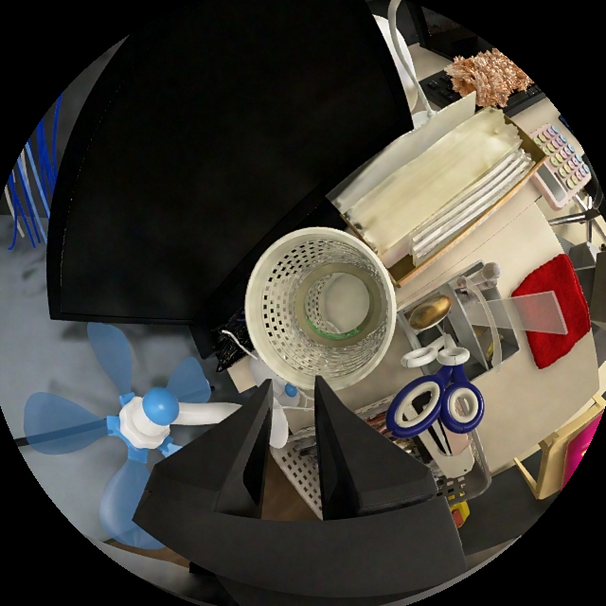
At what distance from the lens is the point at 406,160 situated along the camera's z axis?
0.180 metres

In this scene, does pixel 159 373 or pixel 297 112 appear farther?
pixel 159 373

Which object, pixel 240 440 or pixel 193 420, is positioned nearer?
pixel 240 440

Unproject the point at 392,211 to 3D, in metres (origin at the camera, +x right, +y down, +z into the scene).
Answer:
(0.084, -0.086, 0.183)

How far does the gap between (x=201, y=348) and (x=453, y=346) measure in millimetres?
407

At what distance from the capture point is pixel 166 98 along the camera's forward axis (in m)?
0.082

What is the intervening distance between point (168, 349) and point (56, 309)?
0.230 metres

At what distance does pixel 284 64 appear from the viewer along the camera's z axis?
0.094m

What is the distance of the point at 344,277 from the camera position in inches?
12.45

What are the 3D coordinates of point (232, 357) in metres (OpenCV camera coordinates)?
(-0.137, 0.106, 0.404)

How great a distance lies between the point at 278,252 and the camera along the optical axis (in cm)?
19.7

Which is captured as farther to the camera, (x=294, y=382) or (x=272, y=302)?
(x=272, y=302)

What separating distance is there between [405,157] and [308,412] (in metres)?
0.399

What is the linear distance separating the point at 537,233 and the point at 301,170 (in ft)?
1.118

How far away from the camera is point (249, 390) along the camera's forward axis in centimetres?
45.6

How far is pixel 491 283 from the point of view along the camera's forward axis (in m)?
0.115

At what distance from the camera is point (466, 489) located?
0.173m
